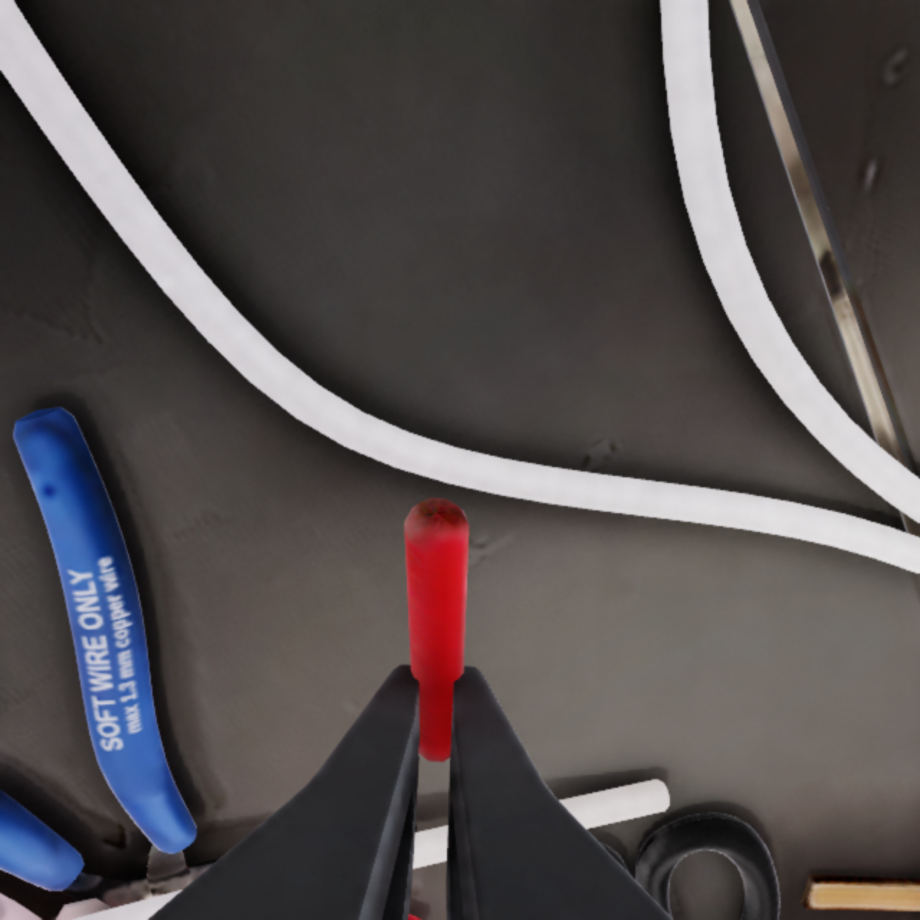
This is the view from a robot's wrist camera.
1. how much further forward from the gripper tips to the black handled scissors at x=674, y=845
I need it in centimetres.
5.0 centimetres from the fingertips.
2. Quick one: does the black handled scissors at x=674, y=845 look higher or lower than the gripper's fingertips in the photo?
In the photo, the black handled scissors at x=674, y=845 appears lower than the gripper's fingertips.
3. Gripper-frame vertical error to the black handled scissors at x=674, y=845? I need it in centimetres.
The up/down offset of the black handled scissors at x=674, y=845 from the tool axis, in the gripper's own frame, is 8.5 centimetres down.
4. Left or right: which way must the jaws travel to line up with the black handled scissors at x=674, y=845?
Right, that's it.
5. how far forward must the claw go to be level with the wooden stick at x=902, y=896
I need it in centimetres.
5.7 centimetres more.
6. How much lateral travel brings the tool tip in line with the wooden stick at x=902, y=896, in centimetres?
About 10.8 centimetres to the right, I think.
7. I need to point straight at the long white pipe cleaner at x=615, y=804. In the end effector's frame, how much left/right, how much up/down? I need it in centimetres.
The alignment correction needed for the long white pipe cleaner at x=615, y=804 in the end effector's frame is 3.6 centimetres to the right and 7.2 centimetres down.
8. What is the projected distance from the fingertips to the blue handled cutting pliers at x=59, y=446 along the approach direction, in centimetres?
4.8 centimetres more.
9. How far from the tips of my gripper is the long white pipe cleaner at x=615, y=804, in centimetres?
About 9.5 centimetres from the long white pipe cleaner at x=615, y=804.
